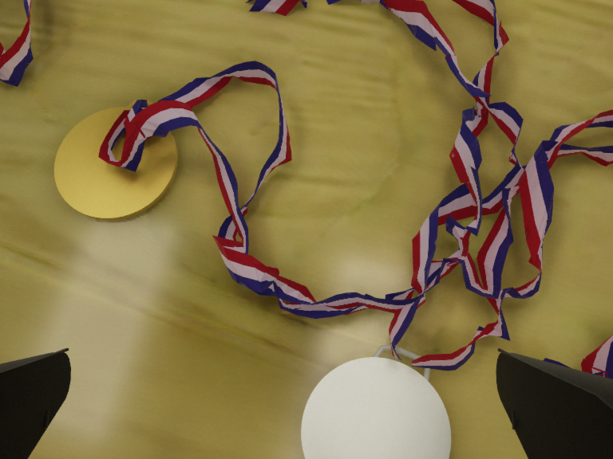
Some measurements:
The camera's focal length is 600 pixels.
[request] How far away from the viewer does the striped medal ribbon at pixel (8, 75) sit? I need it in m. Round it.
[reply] 0.20m
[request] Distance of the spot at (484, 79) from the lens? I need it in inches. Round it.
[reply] 7in
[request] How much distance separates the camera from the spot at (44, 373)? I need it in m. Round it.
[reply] 0.09m
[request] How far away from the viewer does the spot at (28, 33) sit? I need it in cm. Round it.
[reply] 20cm
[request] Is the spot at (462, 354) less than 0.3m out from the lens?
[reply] yes
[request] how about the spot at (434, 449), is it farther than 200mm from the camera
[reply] no
